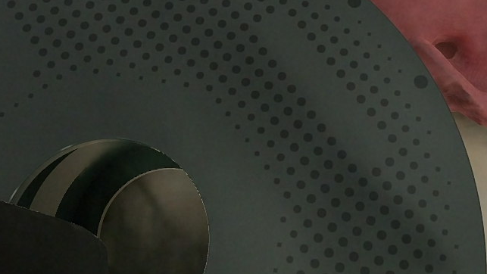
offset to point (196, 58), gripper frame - Left 3.5cm, up 1.7cm, forward 5.7cm
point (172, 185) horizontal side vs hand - Left
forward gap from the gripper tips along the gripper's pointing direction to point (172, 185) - 9.6cm
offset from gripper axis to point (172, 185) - Left 5.7cm, down 4.5cm
